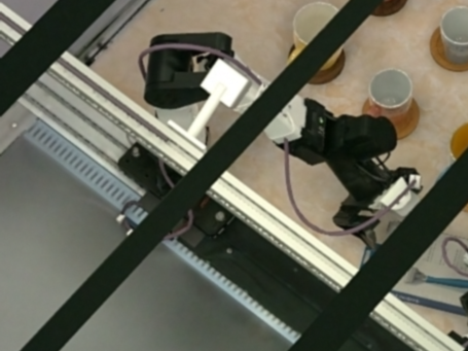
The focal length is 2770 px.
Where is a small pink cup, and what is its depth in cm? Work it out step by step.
Pixel: (387, 94)
Edge pixels: (369, 85), (410, 103)
Span in pixels = √((410 - 369)² + (103 - 85)²) = 45 px
Physical span ≈ 7.0 cm
Depth = focal length · physical span / span in pixels = 2770 · 7.0 / 45 = 430.9 cm
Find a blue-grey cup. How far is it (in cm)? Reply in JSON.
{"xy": [462, 45], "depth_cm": 436.5}
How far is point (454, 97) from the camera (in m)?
4.427
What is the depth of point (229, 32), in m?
4.473
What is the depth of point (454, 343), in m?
3.229
